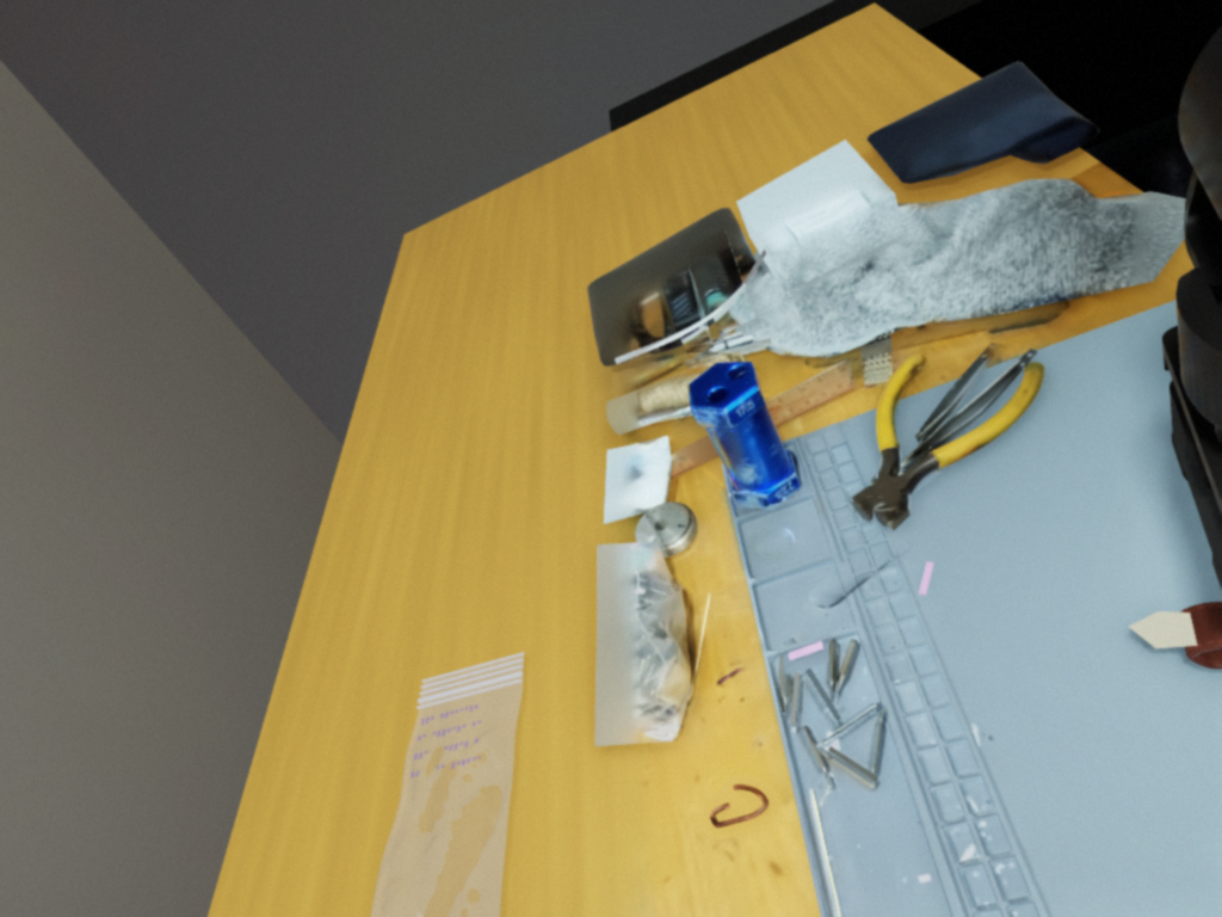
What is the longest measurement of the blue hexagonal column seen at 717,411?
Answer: 86 mm
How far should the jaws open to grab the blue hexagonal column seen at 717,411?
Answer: 33 mm
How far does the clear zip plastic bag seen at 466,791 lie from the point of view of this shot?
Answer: 402 mm
